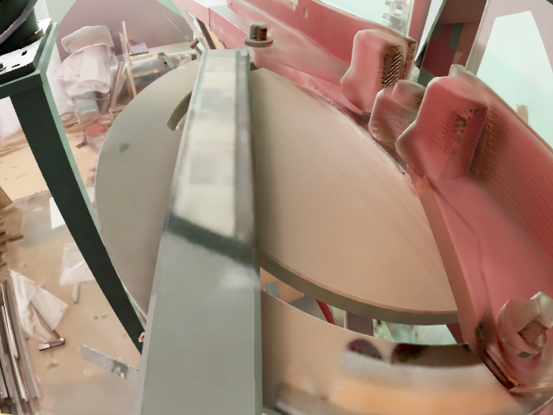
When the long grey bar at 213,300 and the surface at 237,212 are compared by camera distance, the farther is the surface at 237,212.
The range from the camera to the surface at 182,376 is 87 millimetres.
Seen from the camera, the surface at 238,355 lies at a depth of 93 millimetres.
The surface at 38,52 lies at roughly 266 millimetres from the camera.
